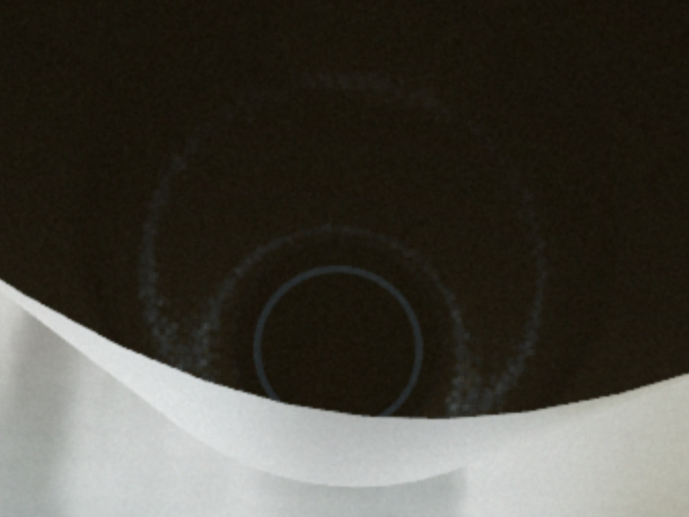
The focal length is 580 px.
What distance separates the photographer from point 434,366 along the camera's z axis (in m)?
0.17

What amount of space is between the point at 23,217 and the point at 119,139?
30mm

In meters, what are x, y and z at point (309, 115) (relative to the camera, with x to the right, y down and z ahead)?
(-0.005, -0.023, 0.109)

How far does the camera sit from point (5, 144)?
0.05 meters

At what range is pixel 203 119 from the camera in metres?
0.09

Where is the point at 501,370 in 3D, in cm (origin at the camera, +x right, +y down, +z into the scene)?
(2.8, 2.1, 9.9)

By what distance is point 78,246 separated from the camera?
0.220 feet

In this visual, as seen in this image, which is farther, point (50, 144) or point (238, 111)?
point (238, 111)

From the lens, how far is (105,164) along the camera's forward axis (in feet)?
0.25

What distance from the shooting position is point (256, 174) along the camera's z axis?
0.12 meters

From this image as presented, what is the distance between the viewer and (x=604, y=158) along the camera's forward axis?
73 millimetres

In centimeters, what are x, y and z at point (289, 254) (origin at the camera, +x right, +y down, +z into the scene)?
(-1.5, 0.1, 17.4)

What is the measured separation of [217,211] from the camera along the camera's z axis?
120 mm

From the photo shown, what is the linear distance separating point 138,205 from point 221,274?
2.19 inches

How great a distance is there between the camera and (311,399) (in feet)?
0.55

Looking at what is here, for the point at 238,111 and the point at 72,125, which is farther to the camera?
the point at 238,111

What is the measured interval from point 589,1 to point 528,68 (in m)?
0.02

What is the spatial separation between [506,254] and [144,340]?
6.6cm

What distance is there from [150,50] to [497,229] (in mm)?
65

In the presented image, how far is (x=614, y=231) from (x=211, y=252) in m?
0.08
